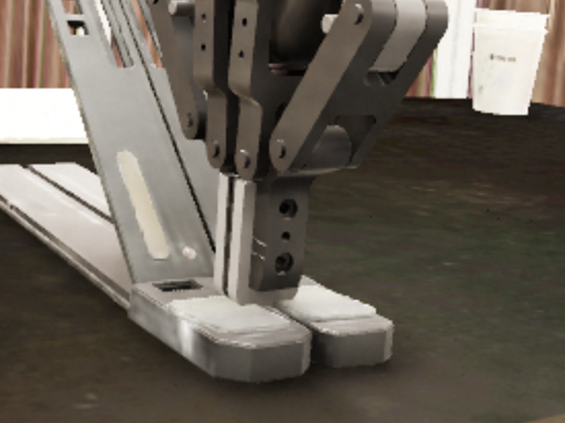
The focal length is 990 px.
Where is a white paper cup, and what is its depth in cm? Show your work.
Pixel: (500, 74)
Edge pixels: (503, 114), (510, 28)
Size in pixels = √((510 - 503)² + (114 - 28)²) = 86 px
Real size ≈ 8.6 cm
Distance from the camera = focal length × real size / size in pixels = 990 × 8.6 / 86 = 99.0 cm
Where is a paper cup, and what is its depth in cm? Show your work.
Pixel: (524, 17)
Edge pixels: (477, 17), (545, 22)
Size in pixels = √((545 - 477)² + (22 - 17)²) = 68 px
Real size ≈ 6.6 cm
Distance from the camera = focal length × real size / size in pixels = 990 × 6.6 / 68 = 96.1 cm
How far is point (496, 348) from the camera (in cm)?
30.8
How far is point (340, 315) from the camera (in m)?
0.288
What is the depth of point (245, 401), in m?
0.254
